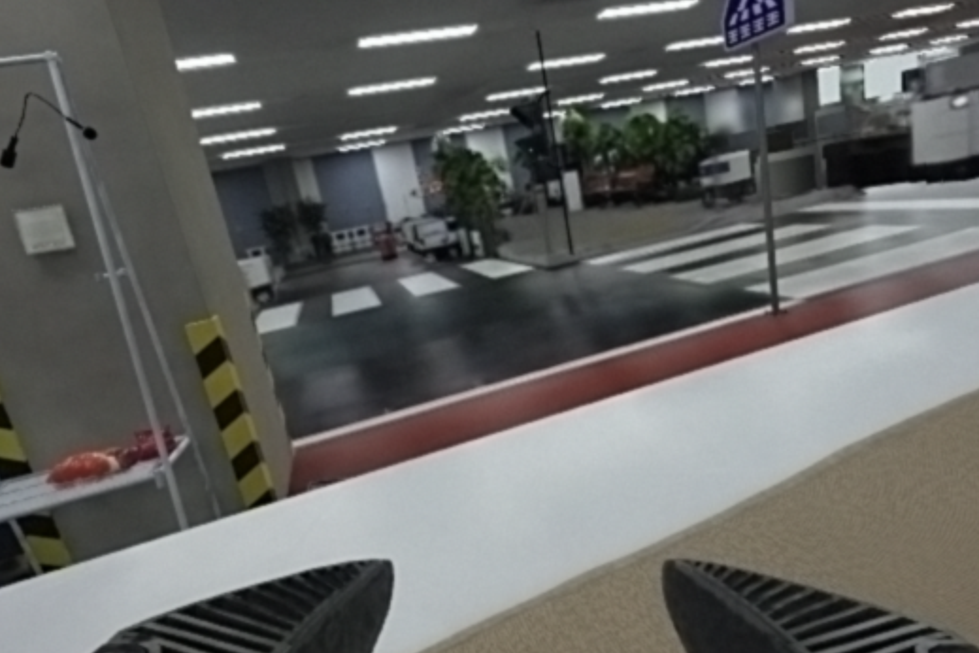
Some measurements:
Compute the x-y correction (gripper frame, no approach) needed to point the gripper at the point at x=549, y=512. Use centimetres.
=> 2.7 centimeters to the right and 8.3 centimeters down
